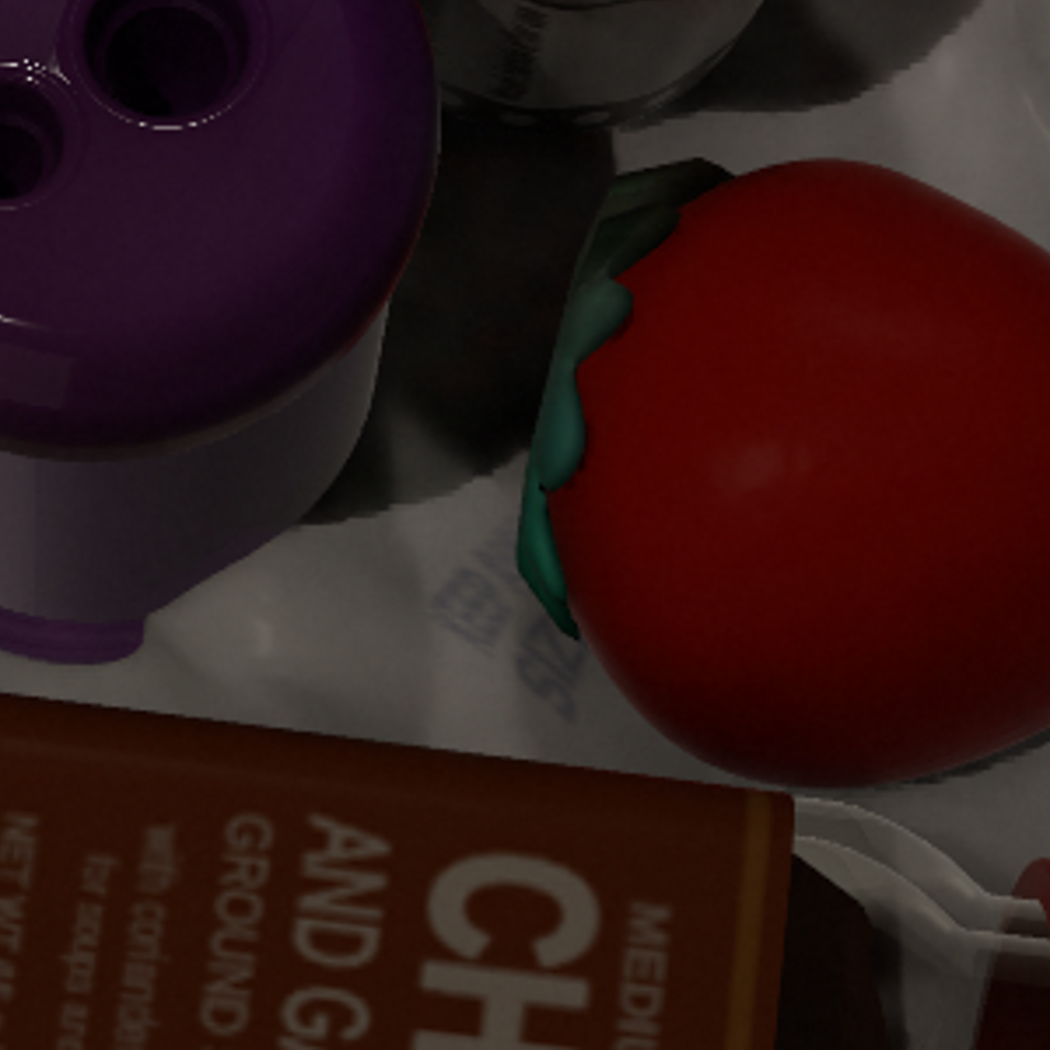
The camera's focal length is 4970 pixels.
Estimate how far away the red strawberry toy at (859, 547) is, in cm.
35.8
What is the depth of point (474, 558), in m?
0.38
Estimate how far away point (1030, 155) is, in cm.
40.2
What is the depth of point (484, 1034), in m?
0.33
